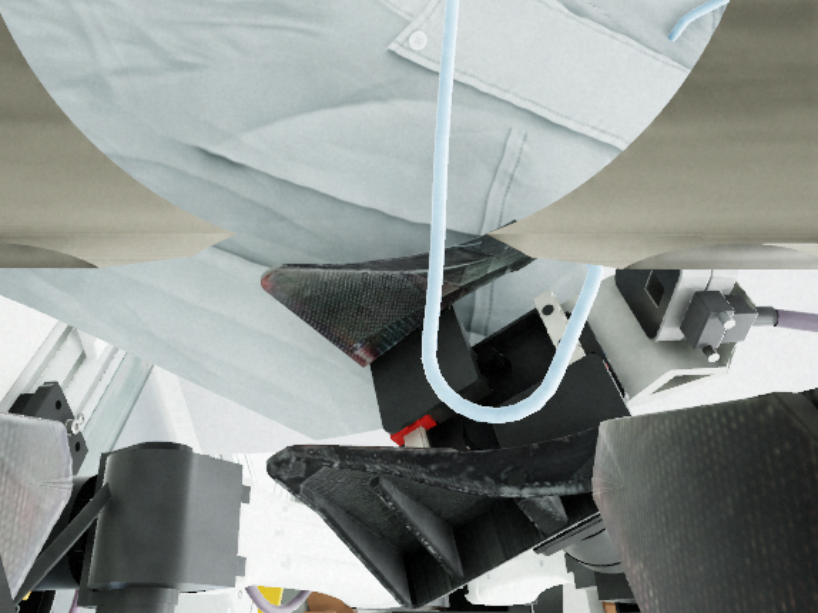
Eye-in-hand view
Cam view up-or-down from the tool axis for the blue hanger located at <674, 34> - Up.
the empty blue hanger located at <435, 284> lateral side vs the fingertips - Right.
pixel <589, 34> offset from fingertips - Right by 0.112m / up by 0.017m / forward by 0.259m.
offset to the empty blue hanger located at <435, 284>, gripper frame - Right by 0.028m / down by 0.033m / forward by 0.107m.
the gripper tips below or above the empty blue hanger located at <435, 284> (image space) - Below.
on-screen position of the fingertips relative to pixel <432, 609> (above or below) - Above.
